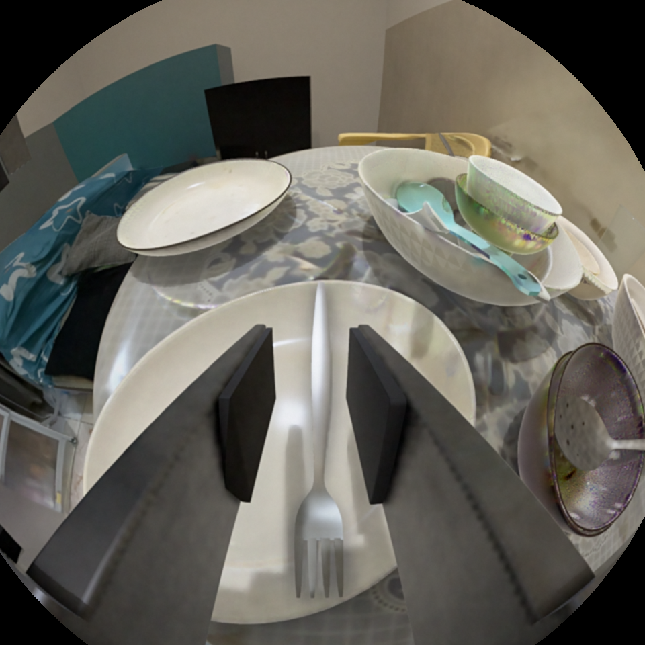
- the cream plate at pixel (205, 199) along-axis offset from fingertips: 22 cm
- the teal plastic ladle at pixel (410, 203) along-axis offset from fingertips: 18 cm
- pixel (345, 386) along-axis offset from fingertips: 5 cm
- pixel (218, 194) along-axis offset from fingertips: 23 cm
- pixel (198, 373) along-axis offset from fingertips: 6 cm
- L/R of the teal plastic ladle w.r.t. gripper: Right
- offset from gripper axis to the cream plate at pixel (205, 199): 13 cm left / 13 cm up
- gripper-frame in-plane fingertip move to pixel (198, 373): 7 cm left / 3 cm down
